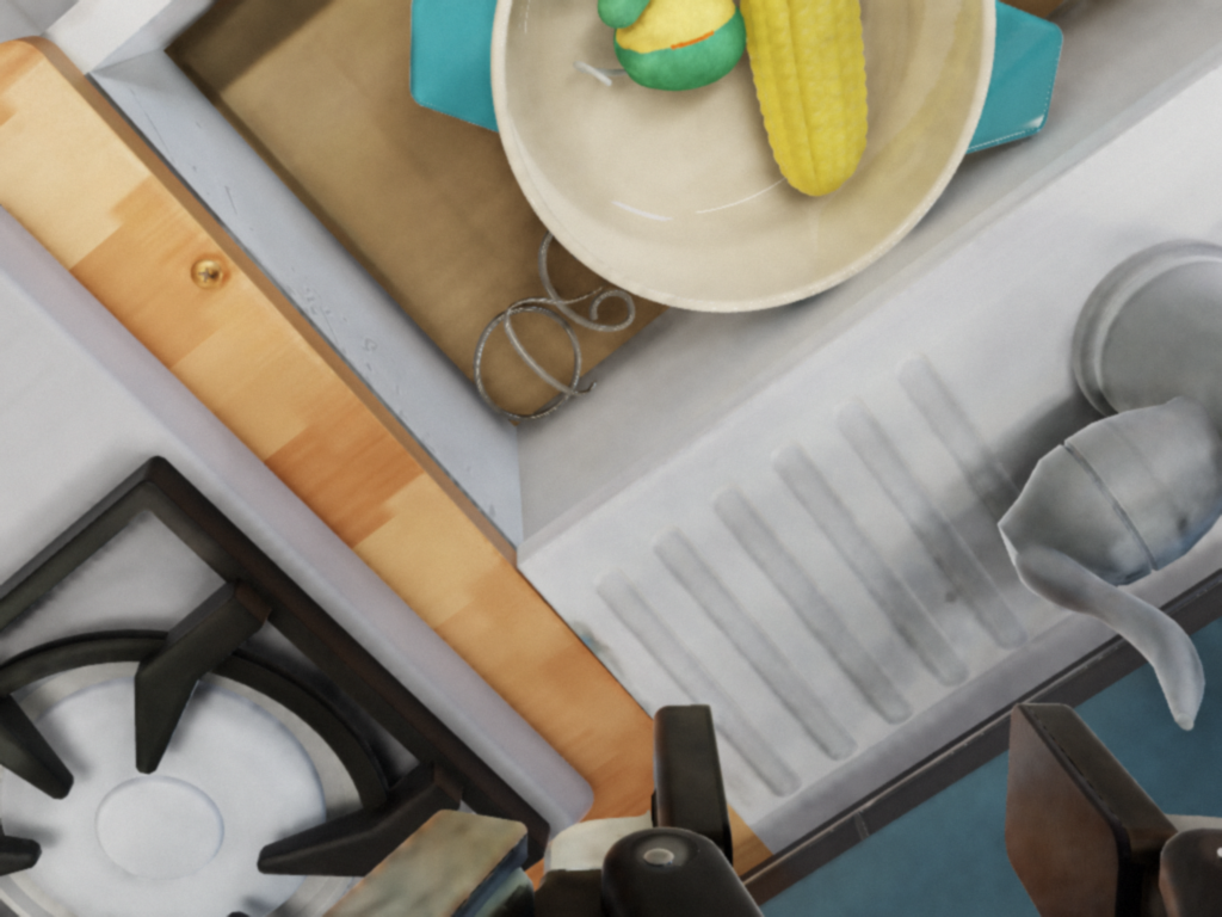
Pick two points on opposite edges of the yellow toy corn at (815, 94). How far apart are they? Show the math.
Physical span ~ 2.9 cm
Edges: (759, 99), (866, 91)
Apparent span = sqrt((866 - 759)**2 + (99 - 91)**2) = 107 px
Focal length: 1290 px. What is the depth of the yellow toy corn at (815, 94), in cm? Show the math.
Depth = focal length * physical span / apparent span = 1290 * 2.9 / 107 = 35.0 cm
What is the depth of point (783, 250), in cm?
36.0
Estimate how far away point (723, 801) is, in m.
0.14
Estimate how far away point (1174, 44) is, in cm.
32.2
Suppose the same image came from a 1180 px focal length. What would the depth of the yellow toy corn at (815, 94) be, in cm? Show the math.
Depth = focal length * physical span / apparent span = 1180 * 2.9 / 107 = 32.0 cm
